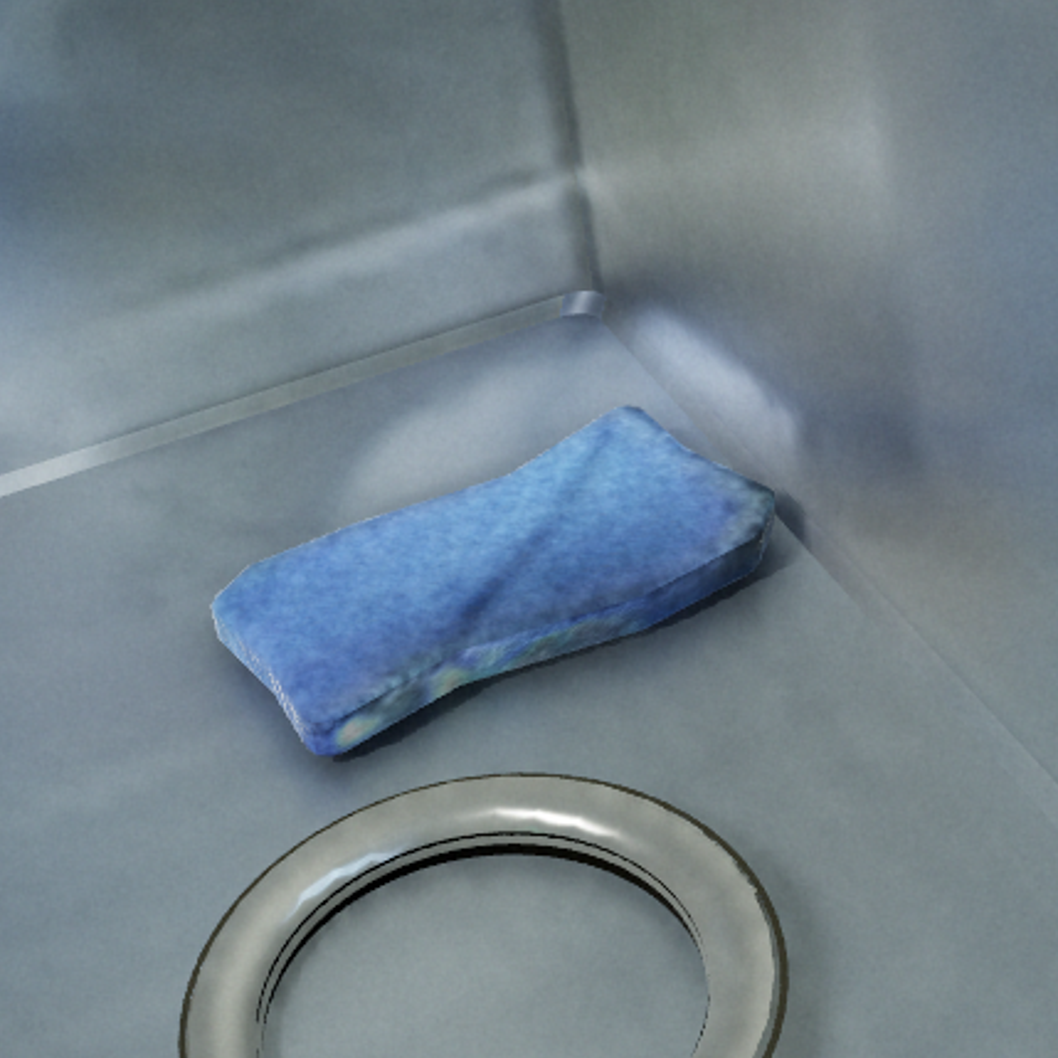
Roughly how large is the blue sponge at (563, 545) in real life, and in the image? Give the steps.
True span: about 13.0 cm
Edge pixels: (258, 678), (737, 471)
Span in the image = sqrt((737 - 258)^2 + (678 - 471)^2) = 522 px
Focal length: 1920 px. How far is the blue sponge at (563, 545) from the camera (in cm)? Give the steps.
Distance = focal length * true span / span in the image = 1920 * 13.0 / 522 = 47.8 cm
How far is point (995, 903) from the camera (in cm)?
36.7
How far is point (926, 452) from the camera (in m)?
0.391
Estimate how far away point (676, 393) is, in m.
0.536
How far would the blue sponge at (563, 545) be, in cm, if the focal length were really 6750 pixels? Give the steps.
Distance = focal length * true span / span in the image = 6750 * 13.0 / 522 = 168.1 cm
